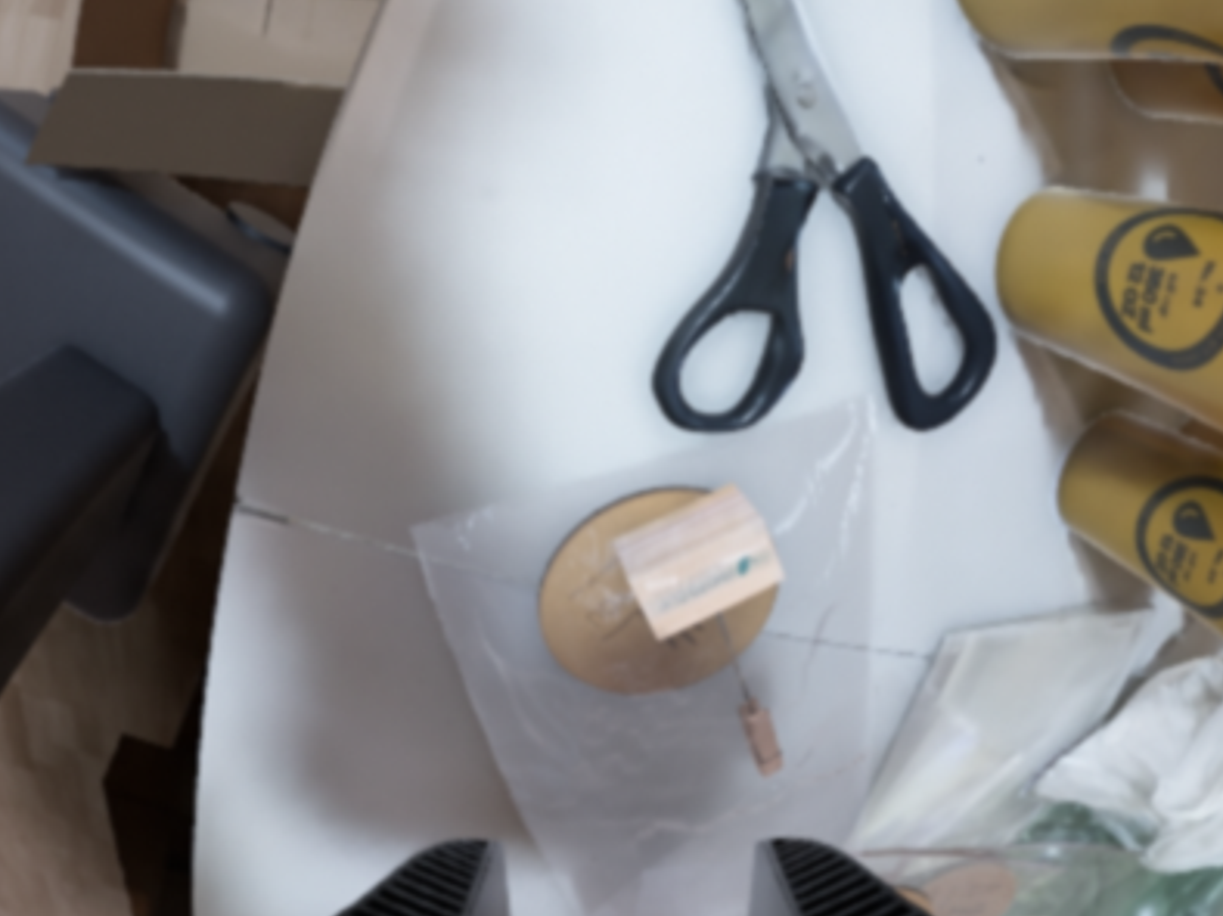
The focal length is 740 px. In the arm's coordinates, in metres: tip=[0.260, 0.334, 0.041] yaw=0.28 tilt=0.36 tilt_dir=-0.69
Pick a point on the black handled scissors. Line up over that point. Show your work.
Black handled scissors: pixel (789, 57)
Going straight down, the gripper lands at: (573, 659)
Offset right in the image ≈ 0.065 m
Offset up in the image ≈ 0.162 m
Image right, in the arm's axes = (cos(yaw), sin(yaw)) = (cos(0.28), sin(0.28)) = (0.961, 0.276)
Image up, in the arm's axes = (-sin(yaw), cos(yaw)) = (-0.276, 0.961)
Move = offset right × image right + offset up × image up = 0.065 × (0.961, 0.276) + 0.162 × (-0.276, 0.961) = (0.018, 0.174) m
Goal = tip + move = (0.260, 0.334) + (0.018, 0.174) = (0.278, 0.508) m
Distance to move = √(0.018² + 0.174²) = 0.175 m
Lined up before the move (within 0.02 m)? 0.175 ≥ 0.02, so no
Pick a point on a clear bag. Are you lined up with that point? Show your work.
Clear bag: pixel (740, 718)
Going straight down, the gripper lands at: (573, 659)
Offset right in the image ≈ 0.054 m
Offset up in the image ≈ -0.037 m
Image right, in the arm's axes = (cos(yaw), sin(yaw)) = (cos(0.28), sin(0.28)) = (0.961, 0.276)
Image up, in the arm's axes = (-sin(yaw), cos(yaw)) = (-0.276, 0.961)
Move = offset right × image right + offset up × image up = 0.054 × (0.961, 0.276) + (-0.037) × (-0.276, 0.961) = (0.062, -0.021) m
Goal = tip + move = (0.260, 0.334) + (0.062, -0.021) = (0.322, 0.313) m
Distance to move = √(0.062² + (-0.021)²) = 0.065 m
Lined up (within 0.02 m)? 0.065 ≥ 0.02, so no
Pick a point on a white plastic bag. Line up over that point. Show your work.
White plastic bag: pixel (1177, 746)
Going straight down, the gripper lands at: (573, 659)
Offset right in the image ≈ 0.307 m
Offset up in the image ≈ -0.130 m
Image right, in the arm's axes = (cos(yaw), sin(yaw)) = (cos(0.28), sin(0.28)) = (0.961, 0.276)
Image up, in the arm's axes = (-sin(yaw), cos(yaw)) = (-0.276, 0.961)
Move = offset right × image right + offset up × image up = 0.307 × (0.961, 0.276) + (-0.130) × (-0.276, 0.961) = (0.331, -0.040) m
Goal = tip + move = (0.260, 0.334) + (0.331, -0.040) = (0.591, 0.294) m
Distance to move = √(0.331² + (-0.040)²) = 0.333 m
Lined up before the move (within 0.02 m)? 0.333 ≥ 0.02, so no
